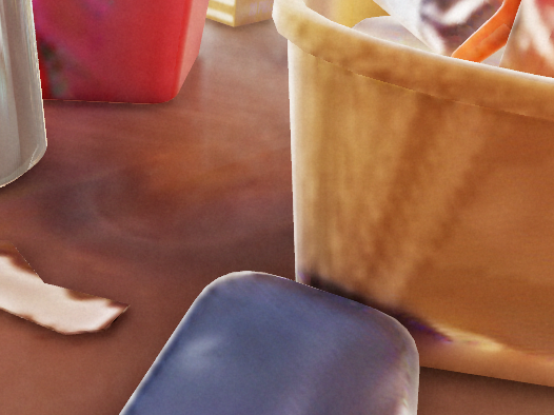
measured depth of the white paper slip at (10, 271) ... 13.5 cm
measured depth of the spot at pixel (98, 147) ... 19.9 cm
measured depth of the spot at pixel (203, 229) ... 16.6 cm
measured depth of the spot at pixel (83, 149) ... 19.7 cm
measured depth of the spot at pixel (4, 396) ... 10.9 cm
